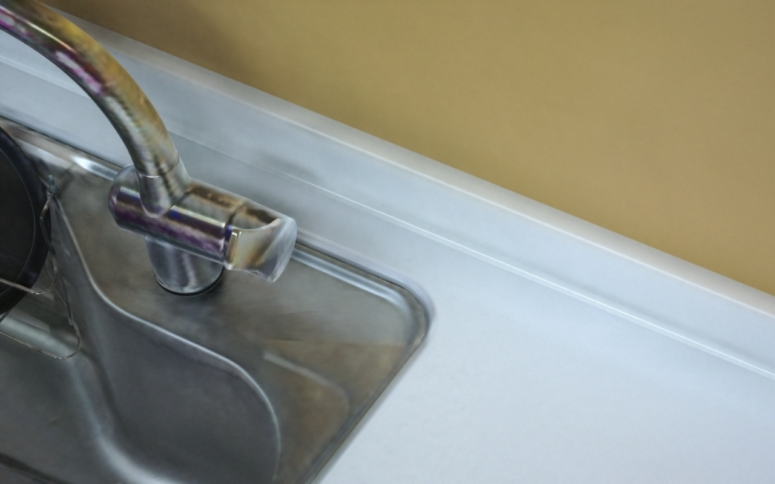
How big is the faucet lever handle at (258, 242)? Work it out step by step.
Physical span ~ 4.7 cm
Edge pixels: (248, 273), (270, 208)
Apparent span = sqrt((270 - 248)**2 + (273 - 208)**2) = 69 px
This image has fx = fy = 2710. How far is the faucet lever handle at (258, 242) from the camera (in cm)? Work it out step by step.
Distance = focal length * physical span / apparent span = 2710 * 4.7 / 69 = 184.6 cm
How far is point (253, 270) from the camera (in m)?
1.803
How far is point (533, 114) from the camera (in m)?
1.785
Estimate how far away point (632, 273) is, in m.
1.821
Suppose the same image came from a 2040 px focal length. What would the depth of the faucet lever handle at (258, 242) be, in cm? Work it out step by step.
Distance = focal length * physical span / apparent span = 2040 * 4.7 / 69 = 139.0 cm
